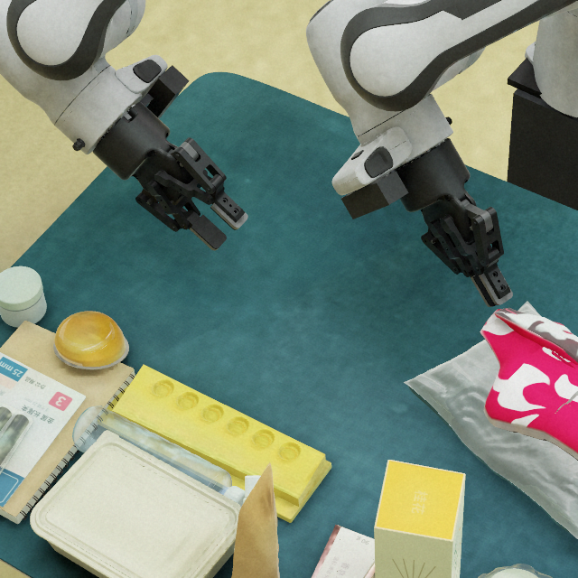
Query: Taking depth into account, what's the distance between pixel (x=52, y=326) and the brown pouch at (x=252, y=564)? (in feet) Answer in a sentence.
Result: The segment joining pixel (x=52, y=326) and the brown pouch at (x=252, y=564) has a length of 1.6 ft.
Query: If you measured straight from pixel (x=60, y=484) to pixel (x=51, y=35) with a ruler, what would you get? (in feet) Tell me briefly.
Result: Straight-line distance, pixel (x=60, y=484) to pixel (x=51, y=35): 1.4 ft.
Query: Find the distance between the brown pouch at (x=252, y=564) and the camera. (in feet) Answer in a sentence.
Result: The camera sees the brown pouch at (x=252, y=564) at a depth of 4.8 ft.
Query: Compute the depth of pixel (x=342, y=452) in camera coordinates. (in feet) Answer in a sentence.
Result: The distance from the camera to pixel (x=342, y=452) comes out to 5.5 ft.
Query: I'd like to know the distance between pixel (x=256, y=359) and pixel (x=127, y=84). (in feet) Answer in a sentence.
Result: The vector from pixel (x=256, y=359) to pixel (x=127, y=84) has a length of 1.1 ft.
